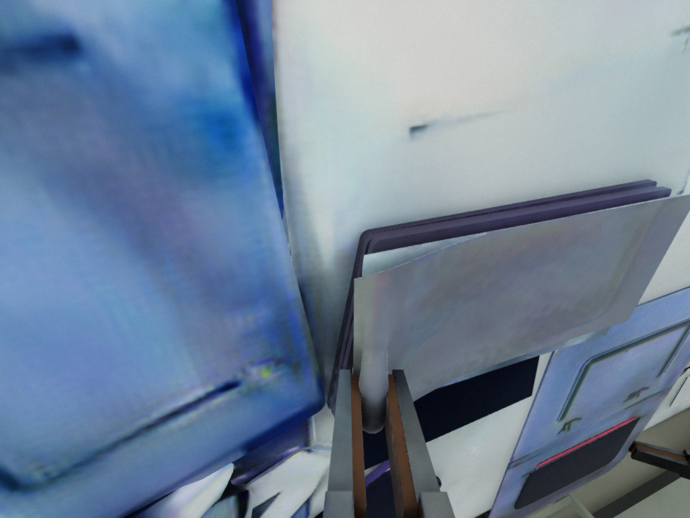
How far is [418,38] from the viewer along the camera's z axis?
4.42 inches

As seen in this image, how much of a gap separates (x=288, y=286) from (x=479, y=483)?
29.2cm

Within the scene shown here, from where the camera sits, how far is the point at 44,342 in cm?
10.1

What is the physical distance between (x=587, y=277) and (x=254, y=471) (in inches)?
7.63

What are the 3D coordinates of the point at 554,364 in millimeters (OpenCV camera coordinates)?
(142, 72, 249)

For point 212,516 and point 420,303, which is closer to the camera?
point 420,303

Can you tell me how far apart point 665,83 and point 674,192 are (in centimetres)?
7.4

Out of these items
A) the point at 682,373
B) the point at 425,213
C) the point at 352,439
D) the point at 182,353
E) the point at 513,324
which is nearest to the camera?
the point at 352,439

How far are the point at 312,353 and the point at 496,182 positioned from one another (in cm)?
10.4

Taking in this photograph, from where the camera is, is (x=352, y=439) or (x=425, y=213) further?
(x=425, y=213)

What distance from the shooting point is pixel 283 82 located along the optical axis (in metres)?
0.105

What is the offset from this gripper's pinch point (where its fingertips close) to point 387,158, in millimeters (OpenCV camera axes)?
(6, -81, 0)

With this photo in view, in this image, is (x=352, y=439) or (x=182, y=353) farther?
(x=182, y=353)

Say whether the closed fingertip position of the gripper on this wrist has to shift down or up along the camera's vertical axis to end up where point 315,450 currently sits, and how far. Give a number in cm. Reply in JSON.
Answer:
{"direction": "down", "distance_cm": 5.5}

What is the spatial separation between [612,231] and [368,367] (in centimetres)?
14.0

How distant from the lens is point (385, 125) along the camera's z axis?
0.122 metres

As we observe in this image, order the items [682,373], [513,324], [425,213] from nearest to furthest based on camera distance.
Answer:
[425,213] → [513,324] → [682,373]

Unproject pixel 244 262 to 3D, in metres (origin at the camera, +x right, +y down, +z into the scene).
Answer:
(-0.032, 0.001, 0.117)

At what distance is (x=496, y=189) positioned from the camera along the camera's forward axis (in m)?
0.155

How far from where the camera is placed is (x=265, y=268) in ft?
0.399

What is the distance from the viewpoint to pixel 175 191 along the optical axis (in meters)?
0.098

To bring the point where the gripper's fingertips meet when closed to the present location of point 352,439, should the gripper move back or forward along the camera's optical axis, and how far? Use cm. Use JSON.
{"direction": "back", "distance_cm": 2.8}

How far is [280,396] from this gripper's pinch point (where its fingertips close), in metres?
0.047

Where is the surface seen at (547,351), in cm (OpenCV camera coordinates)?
(11.6, 5.3, 21.0)

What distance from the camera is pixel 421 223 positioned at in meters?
0.144

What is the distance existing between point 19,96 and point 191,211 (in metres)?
0.041

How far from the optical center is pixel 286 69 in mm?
103
